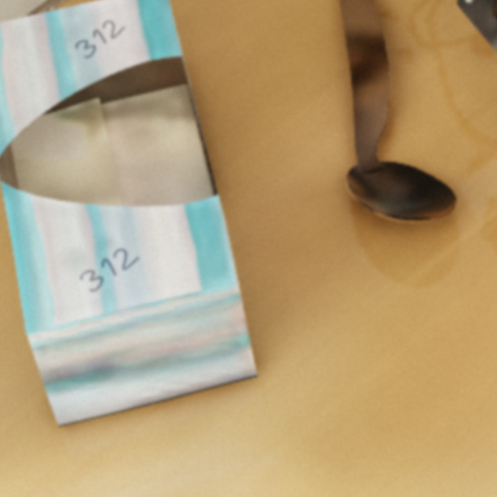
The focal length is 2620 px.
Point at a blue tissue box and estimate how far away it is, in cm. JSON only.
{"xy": [86, 321], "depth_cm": 142.4}
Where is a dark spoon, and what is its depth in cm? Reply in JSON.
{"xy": [369, 76], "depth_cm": 160.7}
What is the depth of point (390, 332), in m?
1.516
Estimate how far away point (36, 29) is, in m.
1.549
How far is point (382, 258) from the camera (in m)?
1.548
